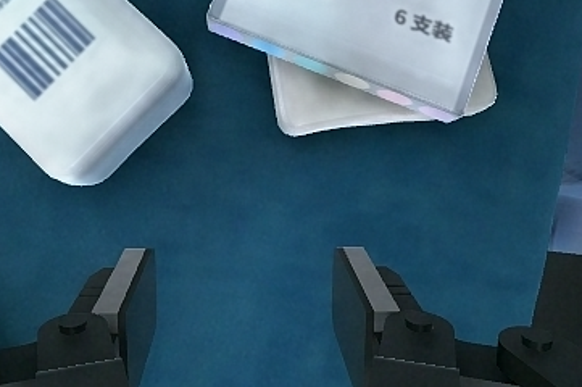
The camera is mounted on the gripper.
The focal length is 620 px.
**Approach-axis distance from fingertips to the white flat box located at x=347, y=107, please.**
82 mm

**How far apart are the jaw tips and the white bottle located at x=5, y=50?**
116 mm

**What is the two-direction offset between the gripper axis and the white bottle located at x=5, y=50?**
Left by 78 mm, up by 55 mm

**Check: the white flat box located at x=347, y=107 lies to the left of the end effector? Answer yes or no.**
No

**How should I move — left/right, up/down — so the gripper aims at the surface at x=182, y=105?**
Left by 24 mm, up by 31 mm

